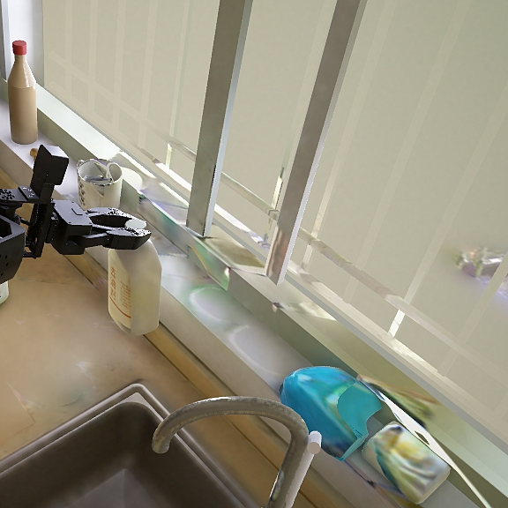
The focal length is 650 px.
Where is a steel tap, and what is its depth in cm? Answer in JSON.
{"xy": [298, 449], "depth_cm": 81.7}
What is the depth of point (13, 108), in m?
1.507
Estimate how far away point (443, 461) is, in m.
0.973
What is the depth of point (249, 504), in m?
1.076
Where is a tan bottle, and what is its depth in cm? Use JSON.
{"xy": [26, 108], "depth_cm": 150.4}
